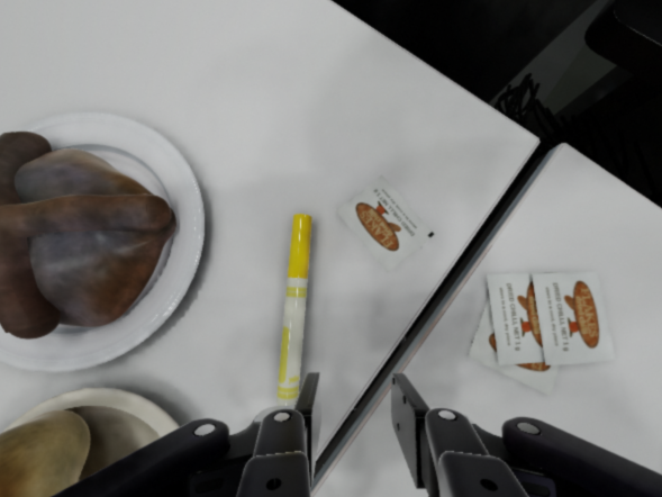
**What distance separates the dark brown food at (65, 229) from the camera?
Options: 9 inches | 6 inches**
6 inches

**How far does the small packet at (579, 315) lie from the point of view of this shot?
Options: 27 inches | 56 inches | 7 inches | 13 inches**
7 inches

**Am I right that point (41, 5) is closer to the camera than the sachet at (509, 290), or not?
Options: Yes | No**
No

